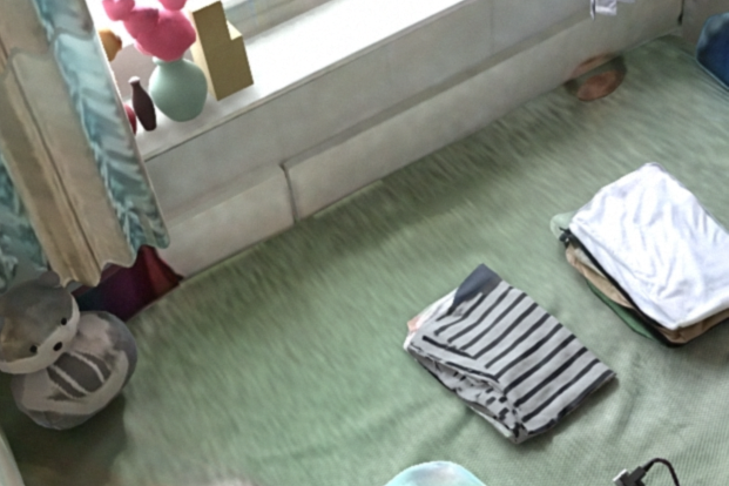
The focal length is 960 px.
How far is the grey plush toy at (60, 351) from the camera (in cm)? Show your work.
Physical size ≈ 30.8 cm
Opposite edges: (16, 284), (100, 410)
Apparent size = √((100 − 16)² + (410 − 284)²) = 151 px
Distance from the camera = focal length × physical size / apparent size = 960 × 30.8 / 151 = 195.8 cm
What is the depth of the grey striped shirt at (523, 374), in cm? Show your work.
Physical size ≈ 32.5 cm
Opposite edges: (450, 306), (567, 414)
Apparent size = √((567 − 450)² + (414 − 306)²) = 159 px
Distance from the camera = focal length × physical size / apparent size = 960 × 32.5 / 159 = 196.2 cm
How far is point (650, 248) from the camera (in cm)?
193.6
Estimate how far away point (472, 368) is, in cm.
189.2
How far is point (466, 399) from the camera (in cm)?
185.8
